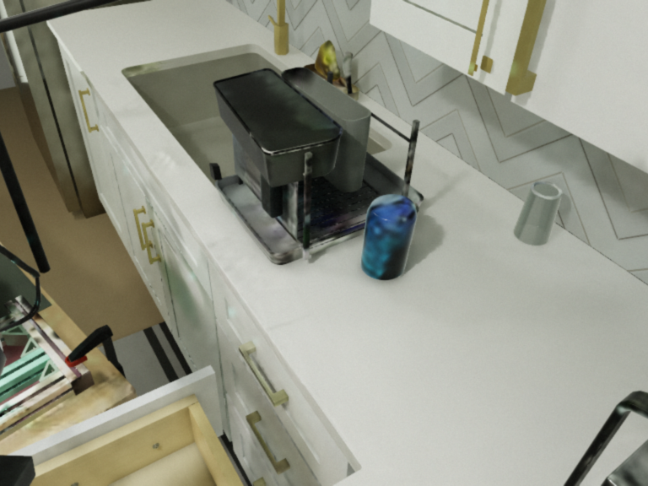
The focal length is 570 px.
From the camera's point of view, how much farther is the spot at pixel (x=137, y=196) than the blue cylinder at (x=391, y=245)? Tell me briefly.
Looks like 0.668 m.
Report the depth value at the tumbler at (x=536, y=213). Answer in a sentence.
I'd estimate 1.069 m.
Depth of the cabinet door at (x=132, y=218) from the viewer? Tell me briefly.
1.872 m from the camera.
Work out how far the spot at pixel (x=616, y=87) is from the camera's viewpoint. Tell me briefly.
About 0.632 m from the camera.
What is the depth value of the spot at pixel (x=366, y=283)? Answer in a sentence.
The spot at pixel (x=366, y=283) sits about 1.010 m away.
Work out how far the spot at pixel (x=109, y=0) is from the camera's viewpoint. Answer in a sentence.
The camera is 0.910 m from the spot at pixel (x=109, y=0).
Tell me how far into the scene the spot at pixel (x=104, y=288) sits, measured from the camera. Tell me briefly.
2.244 m.
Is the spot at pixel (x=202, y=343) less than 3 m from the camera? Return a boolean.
True
